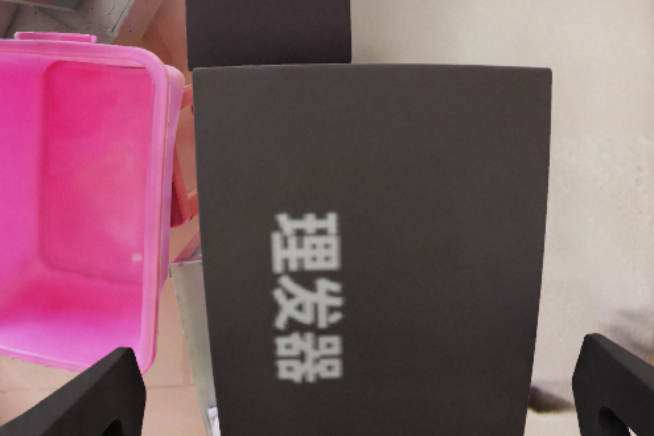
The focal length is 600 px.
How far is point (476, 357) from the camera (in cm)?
10.8
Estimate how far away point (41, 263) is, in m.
1.168
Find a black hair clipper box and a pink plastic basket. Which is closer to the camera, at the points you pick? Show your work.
Black hair clipper box: at (402, 313), depth ~ 10.5 cm
Pink plastic basket: at (45, 209), depth ~ 115.9 cm
Depths: 10.5 < 115.9
Closer: black hair clipper box
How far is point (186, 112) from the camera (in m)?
1.547
